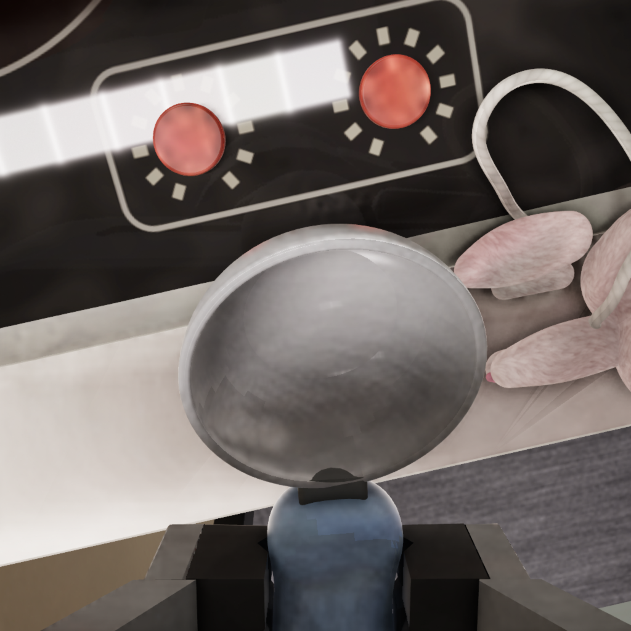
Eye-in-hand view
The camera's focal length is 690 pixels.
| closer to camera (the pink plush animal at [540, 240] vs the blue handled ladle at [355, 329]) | The blue handled ladle |
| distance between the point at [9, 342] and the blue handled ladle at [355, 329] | 0.072 m |
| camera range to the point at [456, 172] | 0.125 m |
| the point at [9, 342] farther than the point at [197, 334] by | 0.056 m |
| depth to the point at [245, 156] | 0.123 m |
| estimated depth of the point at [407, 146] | 0.123 m |
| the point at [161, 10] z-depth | 0.116 m |
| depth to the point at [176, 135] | 0.119 m |
